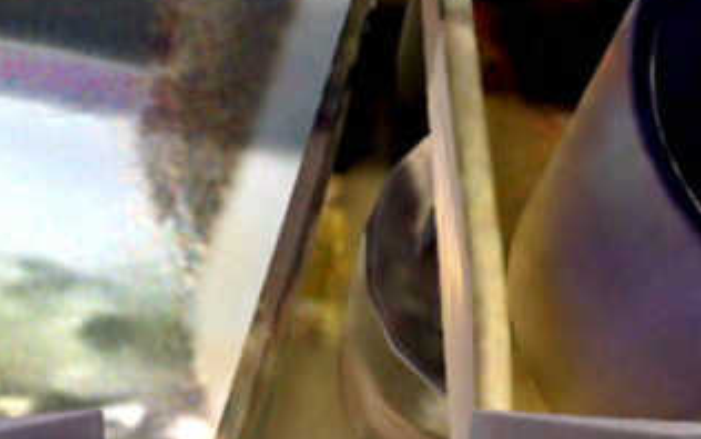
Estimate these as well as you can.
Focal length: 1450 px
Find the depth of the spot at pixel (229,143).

507 millimetres.

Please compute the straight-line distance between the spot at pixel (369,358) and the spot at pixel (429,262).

34 millimetres.

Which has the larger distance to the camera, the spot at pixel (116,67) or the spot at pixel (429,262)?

The spot at pixel (116,67).

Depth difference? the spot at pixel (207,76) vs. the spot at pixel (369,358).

122 millimetres.

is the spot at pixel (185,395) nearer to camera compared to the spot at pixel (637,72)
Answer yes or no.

No.

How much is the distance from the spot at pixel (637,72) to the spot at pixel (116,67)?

306 millimetres.

